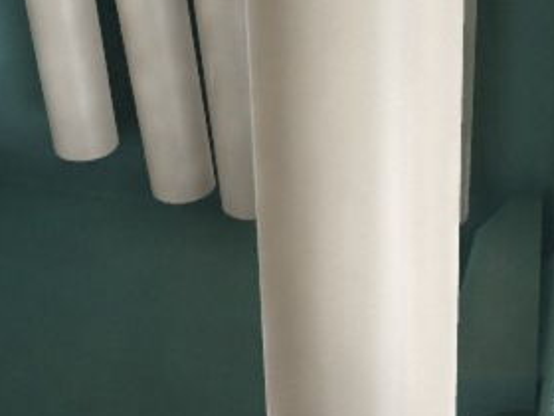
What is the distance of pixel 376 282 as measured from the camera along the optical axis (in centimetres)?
8.8

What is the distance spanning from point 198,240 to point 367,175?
0.734 ft

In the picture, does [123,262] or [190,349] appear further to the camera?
[123,262]

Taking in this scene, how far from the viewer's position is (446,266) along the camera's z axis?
9.1 centimetres

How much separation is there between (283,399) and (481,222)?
204mm

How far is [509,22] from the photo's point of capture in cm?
26.4

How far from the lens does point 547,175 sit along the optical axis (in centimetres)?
27.8

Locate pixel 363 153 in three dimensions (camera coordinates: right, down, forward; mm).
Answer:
(6, -4, 84)

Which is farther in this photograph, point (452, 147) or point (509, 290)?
point (509, 290)

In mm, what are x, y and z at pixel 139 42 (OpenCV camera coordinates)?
(-31, -37, 282)

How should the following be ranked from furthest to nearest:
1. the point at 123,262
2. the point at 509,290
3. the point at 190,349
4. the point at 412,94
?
1. the point at 123,262
2. the point at 190,349
3. the point at 509,290
4. the point at 412,94

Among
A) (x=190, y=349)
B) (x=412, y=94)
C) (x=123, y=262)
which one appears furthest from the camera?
(x=123, y=262)

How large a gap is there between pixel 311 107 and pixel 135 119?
237 millimetres

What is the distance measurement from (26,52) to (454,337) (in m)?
0.243

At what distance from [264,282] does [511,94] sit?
0.189 meters

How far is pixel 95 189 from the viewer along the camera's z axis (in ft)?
1.073

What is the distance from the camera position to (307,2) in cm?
8.1

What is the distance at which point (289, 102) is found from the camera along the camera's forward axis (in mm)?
85

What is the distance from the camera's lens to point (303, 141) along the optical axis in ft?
0.279

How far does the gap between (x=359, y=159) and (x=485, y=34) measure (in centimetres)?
19.1

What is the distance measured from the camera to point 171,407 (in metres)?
0.264

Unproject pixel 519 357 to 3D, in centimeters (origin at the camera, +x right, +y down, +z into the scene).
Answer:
(4.7, 2.9, 23.3)
